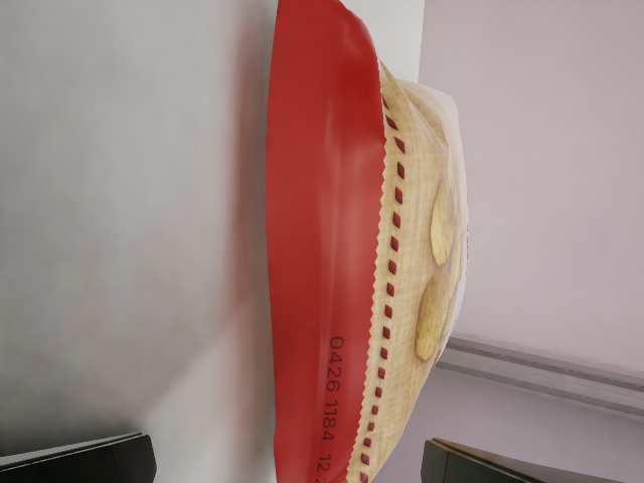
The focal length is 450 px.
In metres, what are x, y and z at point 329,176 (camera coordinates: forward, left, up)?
(0.119, -0.002, 0.017)

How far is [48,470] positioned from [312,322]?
0.243ft

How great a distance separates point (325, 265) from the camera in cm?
12.5

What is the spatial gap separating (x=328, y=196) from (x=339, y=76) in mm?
31

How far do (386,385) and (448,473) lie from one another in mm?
70

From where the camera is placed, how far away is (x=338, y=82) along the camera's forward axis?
0.115 meters

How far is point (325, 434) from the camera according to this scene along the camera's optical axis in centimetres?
14.2

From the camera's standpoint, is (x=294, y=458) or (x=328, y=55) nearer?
(x=328, y=55)

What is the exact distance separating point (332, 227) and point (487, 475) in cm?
7.4

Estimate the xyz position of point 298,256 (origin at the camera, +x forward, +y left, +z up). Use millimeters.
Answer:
(118, 6, -4)

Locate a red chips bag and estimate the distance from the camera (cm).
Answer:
[396,182], 12.6 cm

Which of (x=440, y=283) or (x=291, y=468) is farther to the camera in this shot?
(x=440, y=283)

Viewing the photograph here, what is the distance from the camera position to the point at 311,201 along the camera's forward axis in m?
0.117

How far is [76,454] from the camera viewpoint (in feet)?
0.227

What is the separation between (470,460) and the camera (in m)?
0.067

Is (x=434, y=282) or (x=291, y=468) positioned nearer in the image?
(x=291, y=468)

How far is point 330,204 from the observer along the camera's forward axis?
12.1 centimetres

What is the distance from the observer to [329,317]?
0.130m
